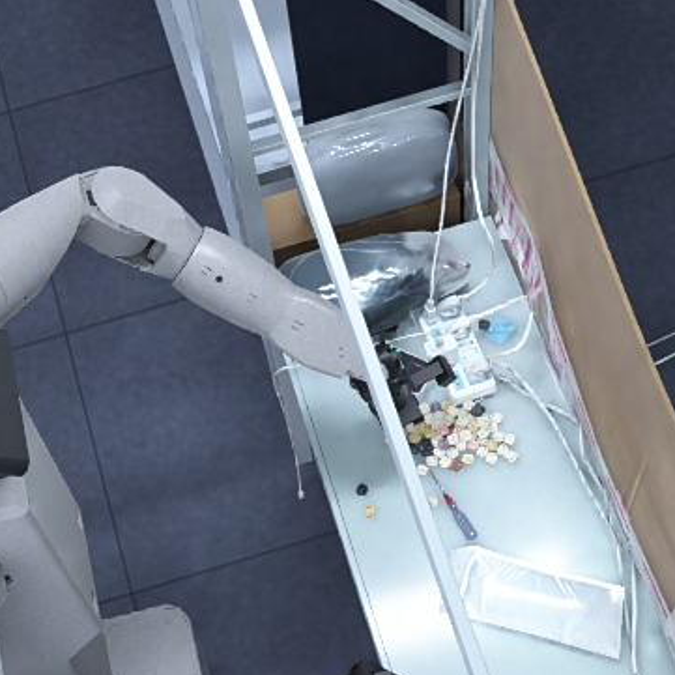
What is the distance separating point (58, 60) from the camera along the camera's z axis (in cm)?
398.7

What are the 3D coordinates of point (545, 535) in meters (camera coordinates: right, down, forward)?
(0.316, 0.302, 2.505)

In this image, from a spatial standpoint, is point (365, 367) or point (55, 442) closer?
point (365, 367)

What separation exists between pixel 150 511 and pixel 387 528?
3.293 feet

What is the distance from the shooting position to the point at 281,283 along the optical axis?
2331mm

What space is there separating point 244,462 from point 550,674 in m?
1.188

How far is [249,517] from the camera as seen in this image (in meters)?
3.393

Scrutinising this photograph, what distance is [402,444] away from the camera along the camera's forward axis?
50.72 inches

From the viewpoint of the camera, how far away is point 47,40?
13.186 feet

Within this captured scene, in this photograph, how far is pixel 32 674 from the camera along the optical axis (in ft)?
7.224

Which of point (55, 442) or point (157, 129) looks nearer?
point (55, 442)

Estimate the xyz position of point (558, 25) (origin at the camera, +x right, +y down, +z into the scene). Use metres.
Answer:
(0.523, -0.740, 3.936)

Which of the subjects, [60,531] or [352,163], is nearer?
[60,531]

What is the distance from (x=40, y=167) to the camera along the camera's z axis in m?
3.843

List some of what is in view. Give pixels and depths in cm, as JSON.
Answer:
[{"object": "white paper packaging", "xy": [571, 604], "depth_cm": 243.2}]

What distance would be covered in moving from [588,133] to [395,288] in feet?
4.327

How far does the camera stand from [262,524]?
3.383 meters

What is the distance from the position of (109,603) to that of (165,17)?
1.386m
